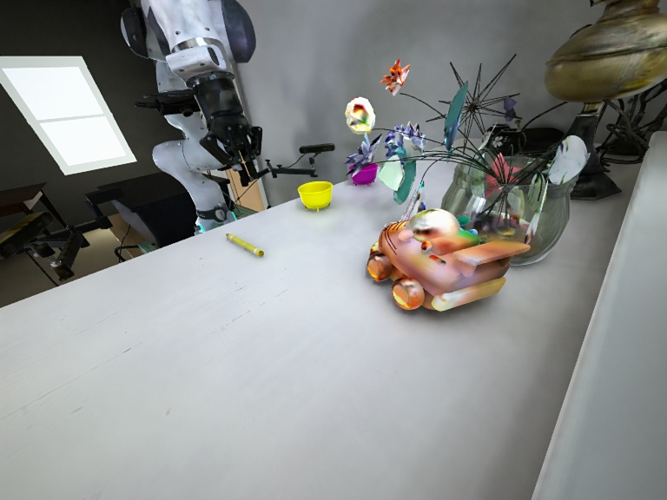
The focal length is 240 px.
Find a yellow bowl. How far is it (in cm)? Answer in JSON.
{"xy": [313, 190], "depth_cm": 42.9}
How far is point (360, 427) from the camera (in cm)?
13.7
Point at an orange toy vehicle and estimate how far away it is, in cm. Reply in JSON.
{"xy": [426, 270], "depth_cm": 18.4}
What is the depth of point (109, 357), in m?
0.195
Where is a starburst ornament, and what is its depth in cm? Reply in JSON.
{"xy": [470, 108], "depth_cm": 63.3}
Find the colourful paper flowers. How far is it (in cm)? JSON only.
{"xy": [541, 189], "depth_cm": 19.1}
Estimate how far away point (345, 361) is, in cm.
17.2
